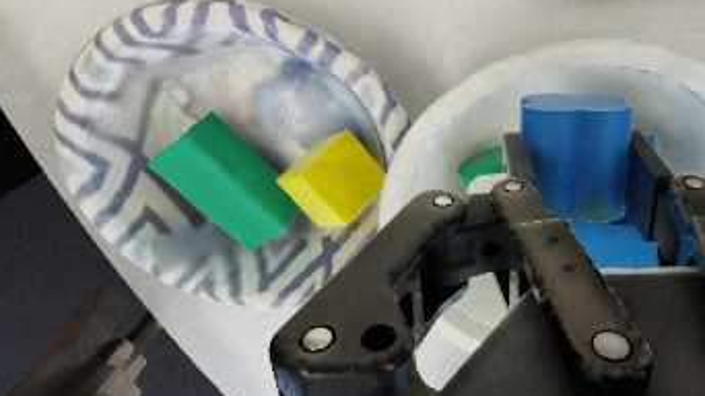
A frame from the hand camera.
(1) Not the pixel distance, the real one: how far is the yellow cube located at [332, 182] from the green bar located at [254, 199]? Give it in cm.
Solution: 4.4 centimeters
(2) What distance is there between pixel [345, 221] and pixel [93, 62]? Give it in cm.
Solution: 11.0 centimeters
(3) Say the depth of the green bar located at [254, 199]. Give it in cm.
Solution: 24.1 centimeters
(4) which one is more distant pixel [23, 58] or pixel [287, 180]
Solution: pixel [23, 58]
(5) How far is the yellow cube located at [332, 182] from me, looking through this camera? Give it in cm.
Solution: 21.4 centimeters
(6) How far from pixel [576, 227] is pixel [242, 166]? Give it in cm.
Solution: 15.2 centimeters
